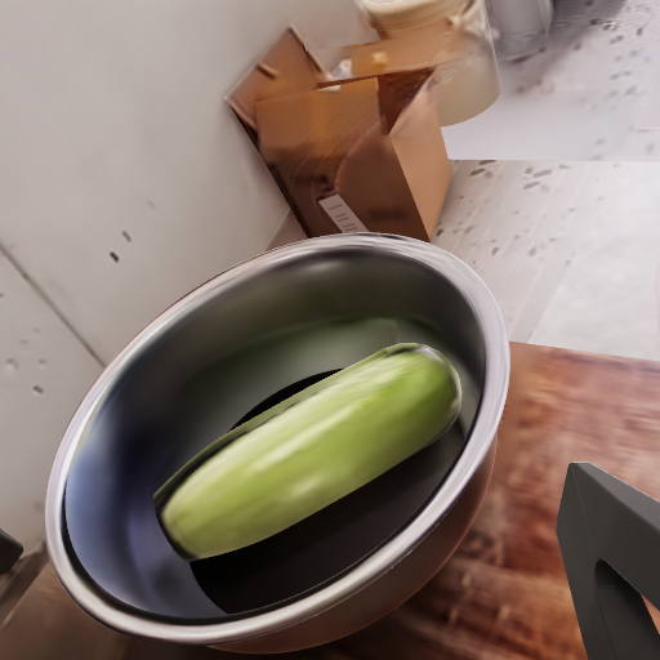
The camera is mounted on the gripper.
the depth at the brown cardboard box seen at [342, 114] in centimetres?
163.4 cm
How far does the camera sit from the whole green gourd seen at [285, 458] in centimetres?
41.0 cm
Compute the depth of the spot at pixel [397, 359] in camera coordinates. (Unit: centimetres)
42.4 cm
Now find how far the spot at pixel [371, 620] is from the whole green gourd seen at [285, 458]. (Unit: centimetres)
9.5 cm
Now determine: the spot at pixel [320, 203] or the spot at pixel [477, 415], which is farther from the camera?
The spot at pixel [320, 203]
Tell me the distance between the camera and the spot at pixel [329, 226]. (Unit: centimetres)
186.4 cm
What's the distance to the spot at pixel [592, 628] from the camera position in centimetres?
10.8 cm
